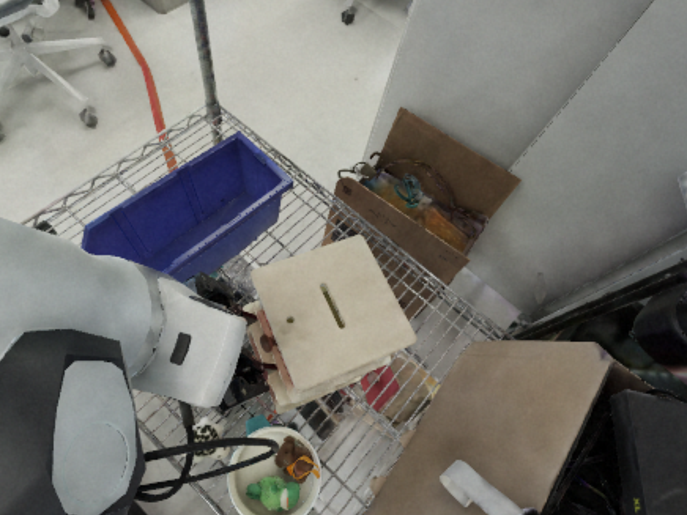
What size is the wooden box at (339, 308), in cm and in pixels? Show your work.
Actual span: about 17.0 cm
Edge pixels: (260, 342), (390, 287)
Span in pixels = sqrt((390 - 260)^2 + (342 - 287)^2) = 141 px
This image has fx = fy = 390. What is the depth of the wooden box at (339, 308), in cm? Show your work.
Depth = focal length * actual span / span in pixels = 390 * 17.0 / 141 = 47.0 cm
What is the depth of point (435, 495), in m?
0.502
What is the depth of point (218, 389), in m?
0.251
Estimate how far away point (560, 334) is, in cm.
104.7
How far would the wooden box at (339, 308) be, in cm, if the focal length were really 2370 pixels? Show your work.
Depth = focal length * actual span / span in pixels = 2370 * 17.0 / 141 = 285.7 cm
